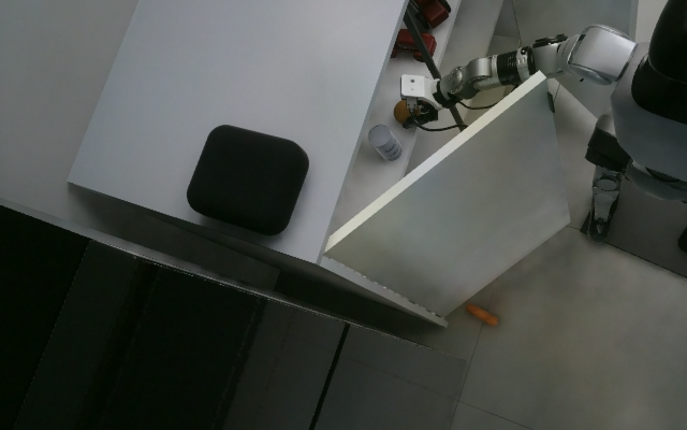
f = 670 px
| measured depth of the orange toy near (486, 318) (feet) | 7 |
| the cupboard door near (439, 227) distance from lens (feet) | 4 |
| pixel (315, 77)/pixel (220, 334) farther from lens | pixel (315, 77) |
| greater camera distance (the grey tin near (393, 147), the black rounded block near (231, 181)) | grey tin |
